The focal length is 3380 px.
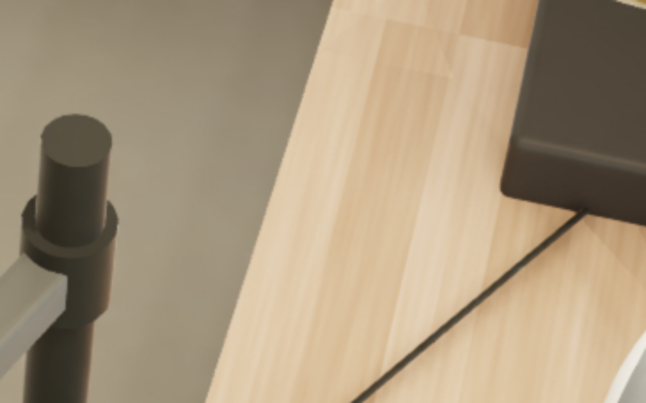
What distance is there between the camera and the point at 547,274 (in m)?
1.819

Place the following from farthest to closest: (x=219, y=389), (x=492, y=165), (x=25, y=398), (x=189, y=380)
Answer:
(x=189, y=380), (x=492, y=165), (x=219, y=389), (x=25, y=398)

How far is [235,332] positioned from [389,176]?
144 mm

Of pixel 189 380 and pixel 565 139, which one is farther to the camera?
pixel 189 380

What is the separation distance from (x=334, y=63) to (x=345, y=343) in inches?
8.03

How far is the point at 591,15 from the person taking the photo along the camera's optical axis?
188.5 centimetres

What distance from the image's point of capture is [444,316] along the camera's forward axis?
1.791 metres

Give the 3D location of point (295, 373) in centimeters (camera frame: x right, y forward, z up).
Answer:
(-1.4, 175.5, -8.9)

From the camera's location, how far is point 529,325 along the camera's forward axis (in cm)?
179.3

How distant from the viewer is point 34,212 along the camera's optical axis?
136.0 cm

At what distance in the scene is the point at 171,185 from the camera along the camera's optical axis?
108.54 inches

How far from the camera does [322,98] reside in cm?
188.8

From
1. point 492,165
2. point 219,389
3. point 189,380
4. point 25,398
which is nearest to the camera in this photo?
point 25,398

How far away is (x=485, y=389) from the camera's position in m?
1.761

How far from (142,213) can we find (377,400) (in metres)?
1.004

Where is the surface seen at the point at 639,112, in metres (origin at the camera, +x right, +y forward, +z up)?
(0.172, 1.838, 0.048)

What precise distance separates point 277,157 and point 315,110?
90.9 cm

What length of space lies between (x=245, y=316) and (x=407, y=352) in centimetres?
8.7

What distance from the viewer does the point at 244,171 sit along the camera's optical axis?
2776mm

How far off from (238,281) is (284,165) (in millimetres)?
851

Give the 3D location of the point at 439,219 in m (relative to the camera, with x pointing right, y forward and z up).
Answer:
(0.063, 1.837, -0.010)

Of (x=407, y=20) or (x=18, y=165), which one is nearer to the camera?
(x=407, y=20)
